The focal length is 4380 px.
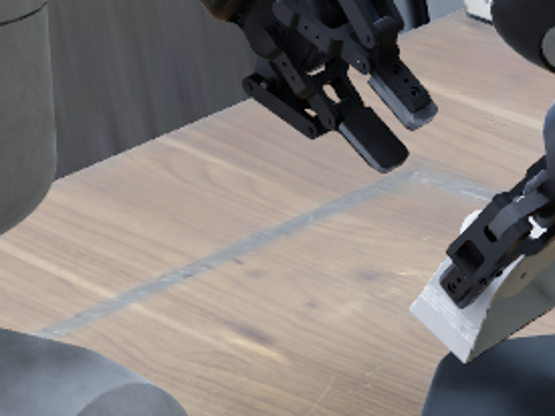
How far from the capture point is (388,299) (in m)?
2.815

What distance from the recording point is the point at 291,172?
304.0 centimetres

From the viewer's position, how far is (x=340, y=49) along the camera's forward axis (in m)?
2.406

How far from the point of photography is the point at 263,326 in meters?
2.812

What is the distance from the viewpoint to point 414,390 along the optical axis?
2.685 metres

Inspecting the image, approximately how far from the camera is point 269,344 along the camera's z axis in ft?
9.137

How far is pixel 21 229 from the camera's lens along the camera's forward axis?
3032 mm

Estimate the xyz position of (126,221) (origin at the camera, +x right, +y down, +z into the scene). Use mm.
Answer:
(-104, 9, 3012)

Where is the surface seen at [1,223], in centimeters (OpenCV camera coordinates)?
(-11.6, 0.6, 184.5)

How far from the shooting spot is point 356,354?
9.016 feet

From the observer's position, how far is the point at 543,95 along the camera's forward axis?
3.088 metres
